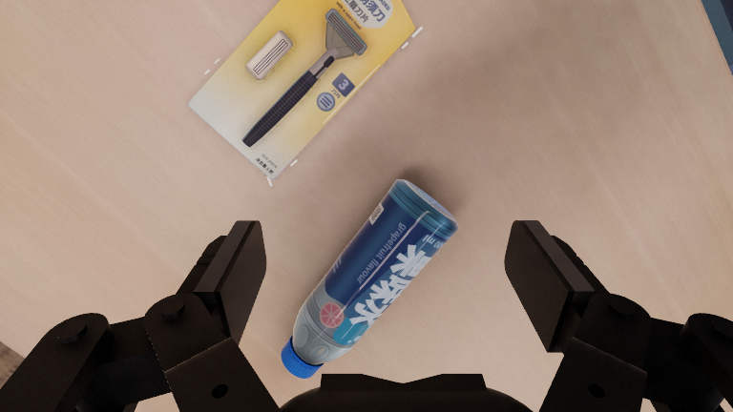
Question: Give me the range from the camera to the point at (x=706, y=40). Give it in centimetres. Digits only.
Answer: 32.9

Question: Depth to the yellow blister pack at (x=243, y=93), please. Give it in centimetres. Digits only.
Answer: 30.3

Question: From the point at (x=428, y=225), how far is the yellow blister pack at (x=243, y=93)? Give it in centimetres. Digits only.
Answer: 18.6

